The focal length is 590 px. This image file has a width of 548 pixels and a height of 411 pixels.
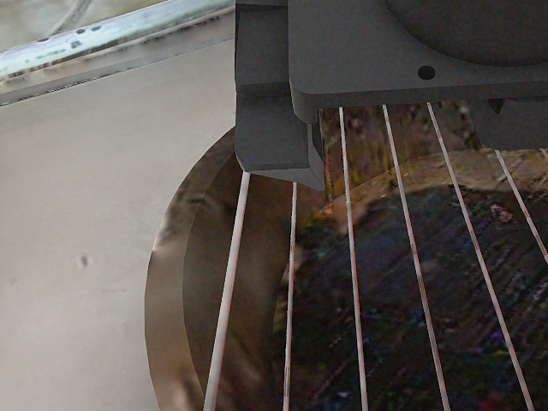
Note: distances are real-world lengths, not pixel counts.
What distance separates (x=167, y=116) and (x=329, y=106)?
477 millimetres

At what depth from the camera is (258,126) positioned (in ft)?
0.541

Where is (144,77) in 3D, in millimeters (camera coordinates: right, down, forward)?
(-149, -147, 676)

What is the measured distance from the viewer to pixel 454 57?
0.133m

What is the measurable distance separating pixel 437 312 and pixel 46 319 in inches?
9.74

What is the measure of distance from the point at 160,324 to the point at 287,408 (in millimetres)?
64

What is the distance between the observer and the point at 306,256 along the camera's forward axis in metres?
0.328

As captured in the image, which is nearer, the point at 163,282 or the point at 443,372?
the point at 163,282

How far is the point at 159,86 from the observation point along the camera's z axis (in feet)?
2.142

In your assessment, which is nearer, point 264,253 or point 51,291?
point 264,253

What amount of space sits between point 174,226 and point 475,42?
170mm

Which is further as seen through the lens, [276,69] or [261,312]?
[261,312]

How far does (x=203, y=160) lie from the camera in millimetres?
307

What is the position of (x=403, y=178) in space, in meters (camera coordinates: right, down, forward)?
(0.083, -0.017, 0.376)

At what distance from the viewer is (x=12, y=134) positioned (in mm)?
594

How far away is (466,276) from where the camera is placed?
30.1 centimetres

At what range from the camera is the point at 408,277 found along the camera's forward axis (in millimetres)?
305
